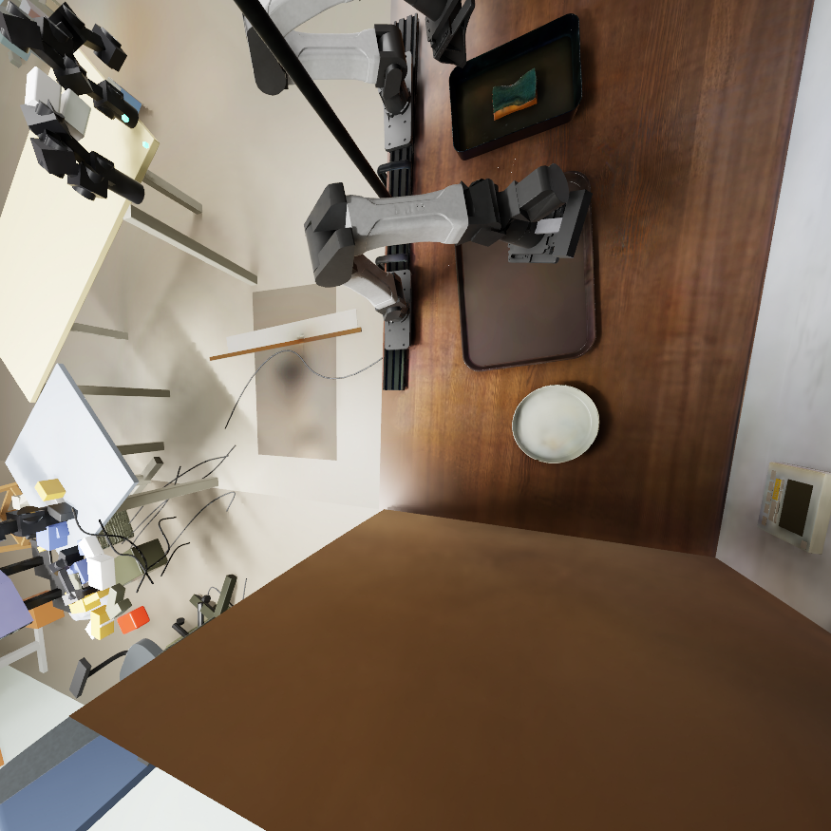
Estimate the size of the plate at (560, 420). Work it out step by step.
Physical size ≈ 18.6 cm
Edge pixels: (543, 387), (567, 461)
Apparent size = √((567 - 543)² + (461 - 387)²) = 78 px
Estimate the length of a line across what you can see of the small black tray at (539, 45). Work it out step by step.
Physical size ≈ 20.1 cm
Edge pixels: (502, 44), (535, 134)
Apparent size = √((535 - 502)² + (134 - 44)²) = 96 px
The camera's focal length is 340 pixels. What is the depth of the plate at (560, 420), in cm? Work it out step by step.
Depth = focal length · physical size / apparent size = 340 · 18.6 / 78 = 81.1 cm
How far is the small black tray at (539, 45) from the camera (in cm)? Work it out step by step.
Depth = focal length · physical size / apparent size = 340 · 20.1 / 96 = 71.2 cm
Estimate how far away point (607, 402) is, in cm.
80.3
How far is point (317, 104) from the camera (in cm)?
55.8
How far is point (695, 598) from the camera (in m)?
0.568
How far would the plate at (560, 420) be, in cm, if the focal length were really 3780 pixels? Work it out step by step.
Depth = focal length · physical size / apparent size = 3780 · 18.6 / 78 = 901.4 cm
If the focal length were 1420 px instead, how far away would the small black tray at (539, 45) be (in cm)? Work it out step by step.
Depth = focal length · physical size / apparent size = 1420 · 20.1 / 96 = 297.3 cm
